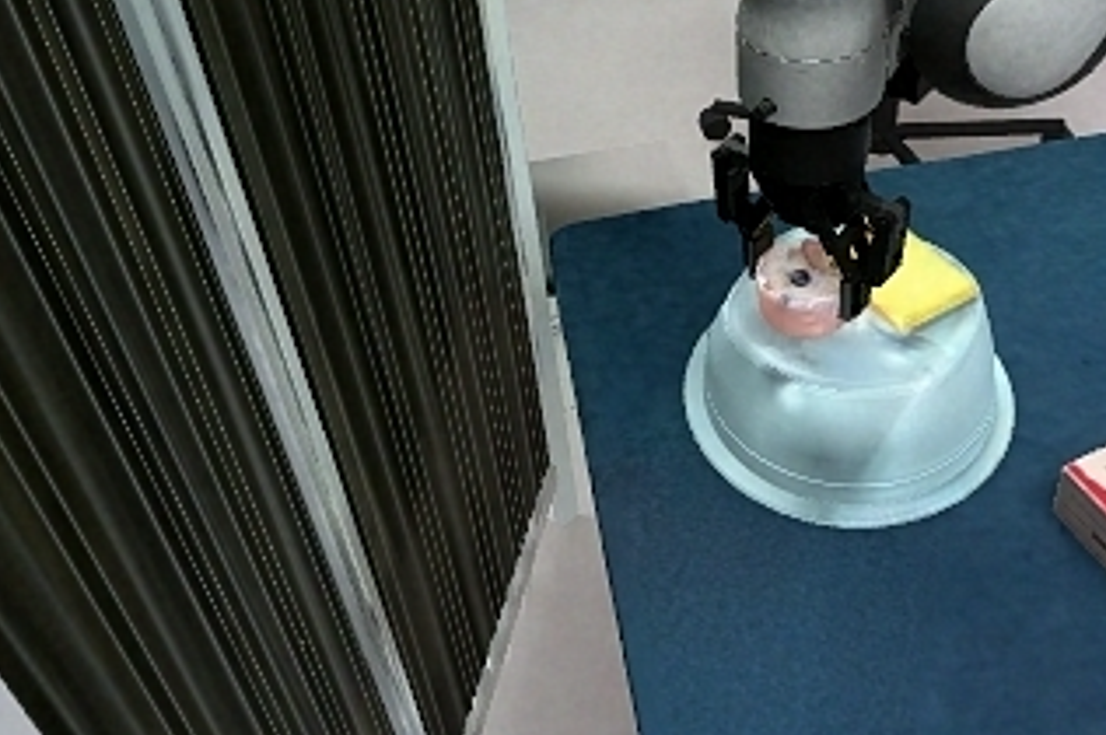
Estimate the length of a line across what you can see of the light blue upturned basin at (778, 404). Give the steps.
Physical span ≈ 24.9 cm
Edge pixels: (683, 390), (1014, 415)
Span in the image = √((1014 - 683)² + (415 - 390)²) = 332 px
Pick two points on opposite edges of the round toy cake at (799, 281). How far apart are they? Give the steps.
Physical span ≈ 7.2 cm
Edge pixels: (796, 238), (803, 338)
Span in the image = √((803 - 796)² + (338 - 238)²) = 100 px
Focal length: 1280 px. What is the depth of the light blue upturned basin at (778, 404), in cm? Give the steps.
Depth = focal length × physical span / span in the image = 1280 × 24.9 / 332 = 96.0 cm
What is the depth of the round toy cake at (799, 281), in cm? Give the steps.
Depth = focal length × physical span / span in the image = 1280 × 7.2 / 100 = 92.2 cm
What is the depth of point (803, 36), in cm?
70.9
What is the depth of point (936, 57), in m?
0.631
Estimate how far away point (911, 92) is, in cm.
79.7
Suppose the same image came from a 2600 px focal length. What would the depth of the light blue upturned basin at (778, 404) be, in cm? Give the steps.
Depth = focal length × physical span / span in the image = 2600 × 24.9 / 332 = 195.0 cm
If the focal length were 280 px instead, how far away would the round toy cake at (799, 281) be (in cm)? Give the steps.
Depth = focal length × physical span / span in the image = 280 × 7.2 / 100 = 20.2 cm
